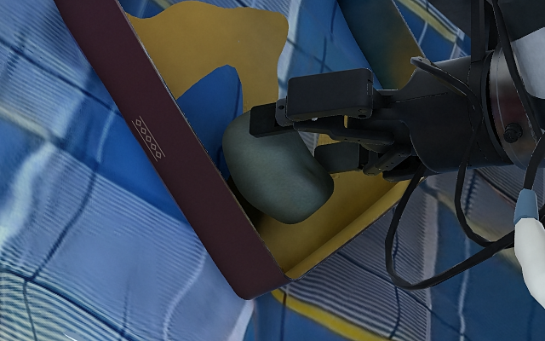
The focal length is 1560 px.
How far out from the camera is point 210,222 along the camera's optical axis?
3.549 ft

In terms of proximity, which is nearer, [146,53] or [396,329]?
[146,53]

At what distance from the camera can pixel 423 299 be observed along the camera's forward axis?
4.087ft

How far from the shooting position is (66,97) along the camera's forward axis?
3.460 feet

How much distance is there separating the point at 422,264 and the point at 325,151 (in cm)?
16.4

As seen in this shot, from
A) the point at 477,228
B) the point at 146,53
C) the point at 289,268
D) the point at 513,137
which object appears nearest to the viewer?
the point at 513,137

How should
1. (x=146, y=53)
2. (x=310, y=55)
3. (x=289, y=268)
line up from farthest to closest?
(x=310, y=55) > (x=289, y=268) > (x=146, y=53)

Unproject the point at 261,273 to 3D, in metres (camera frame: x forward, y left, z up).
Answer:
(1.074, 0.008, -0.070)

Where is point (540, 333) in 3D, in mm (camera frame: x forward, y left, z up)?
(1336, -229, -139)

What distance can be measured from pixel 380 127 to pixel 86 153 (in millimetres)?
198

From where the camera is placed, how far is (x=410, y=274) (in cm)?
124.5

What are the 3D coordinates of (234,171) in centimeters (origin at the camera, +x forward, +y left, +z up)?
(110.6, 2.7, -0.1)

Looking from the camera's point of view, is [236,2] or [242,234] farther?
[236,2]

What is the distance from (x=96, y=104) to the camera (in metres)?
1.07

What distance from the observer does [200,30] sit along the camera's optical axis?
3.845 feet

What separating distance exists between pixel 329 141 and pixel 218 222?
0.18 meters

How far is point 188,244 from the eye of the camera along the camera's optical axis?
1087mm

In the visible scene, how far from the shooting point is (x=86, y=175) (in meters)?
1.05

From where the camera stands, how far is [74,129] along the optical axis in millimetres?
1050

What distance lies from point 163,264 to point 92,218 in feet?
0.21

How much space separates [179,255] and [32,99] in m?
0.15

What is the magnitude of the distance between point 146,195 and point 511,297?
0.39m
